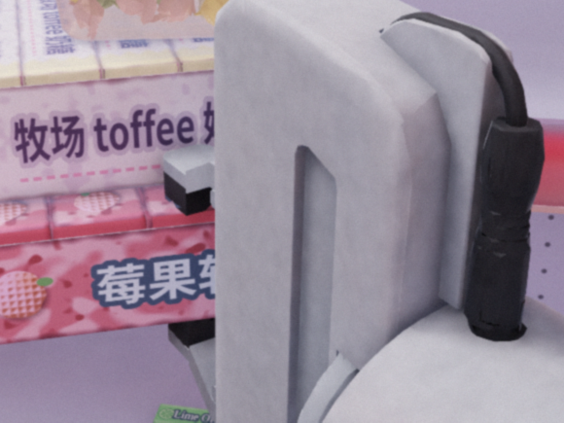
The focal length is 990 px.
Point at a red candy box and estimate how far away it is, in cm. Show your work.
Location: (98, 270)
Opposite edges: (79, 191), (92, 333)
Apparent size = √((92 − 79)² + (333 − 191)²) = 143 px
Real size ≈ 4.5 cm
Depth = focal length × real size ÷ apparent size = 990 × 4.5 ÷ 143 = 31.2 cm
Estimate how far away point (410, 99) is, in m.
0.197
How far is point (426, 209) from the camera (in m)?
0.201
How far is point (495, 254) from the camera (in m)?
0.194
